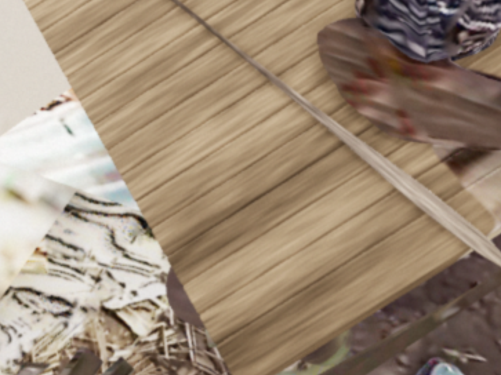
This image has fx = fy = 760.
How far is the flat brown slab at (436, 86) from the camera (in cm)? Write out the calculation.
True size ≈ 10.8 cm
Edge pixels: (415, 141), (449, 56)
Size in pixels = √((449 - 415)² + (141 - 56)²) = 92 px
Depth = focal length · true size / size in pixels = 760 · 10.8 / 92 = 89.2 cm
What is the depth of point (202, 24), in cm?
97.7
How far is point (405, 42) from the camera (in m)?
0.89
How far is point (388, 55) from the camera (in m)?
0.90
